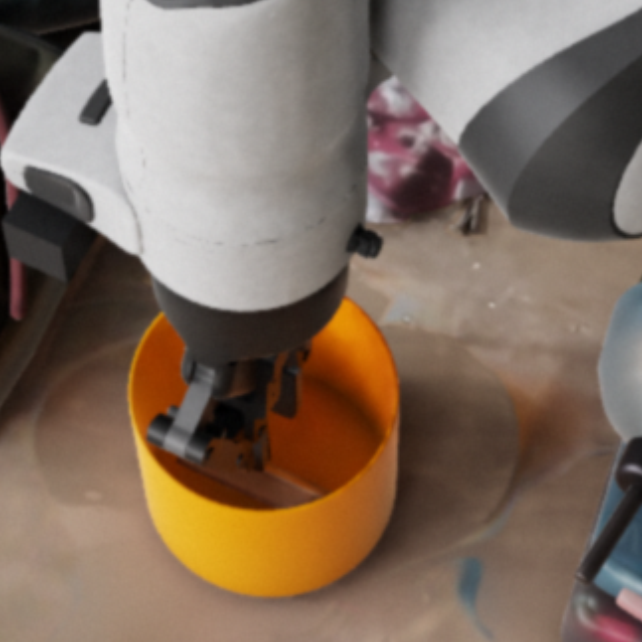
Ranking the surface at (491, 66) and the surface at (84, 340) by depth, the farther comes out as the surface at (84, 340).
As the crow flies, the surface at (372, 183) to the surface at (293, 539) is 20.9 centimeters.
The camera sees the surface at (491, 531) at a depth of 114.3 centimeters.
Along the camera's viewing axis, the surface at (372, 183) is 121.2 centimeters out.
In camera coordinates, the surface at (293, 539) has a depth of 107.4 centimeters.
